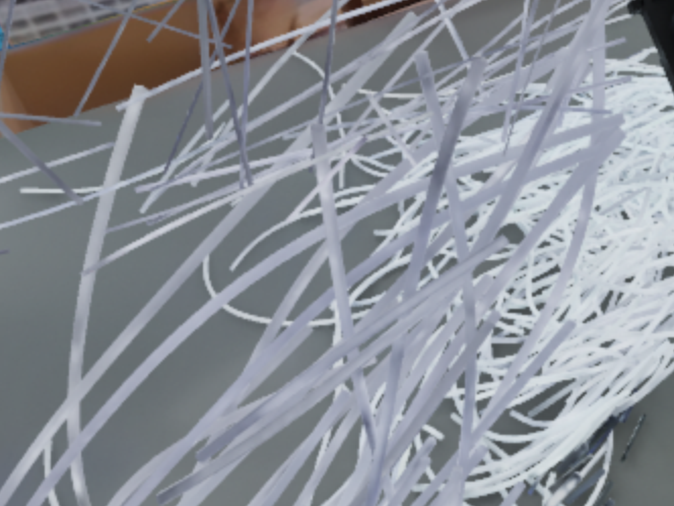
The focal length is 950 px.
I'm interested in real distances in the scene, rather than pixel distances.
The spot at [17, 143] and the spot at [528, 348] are 23.7cm apart.
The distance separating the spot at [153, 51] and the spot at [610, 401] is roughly 119.4cm.
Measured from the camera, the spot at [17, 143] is 30.6cm away.
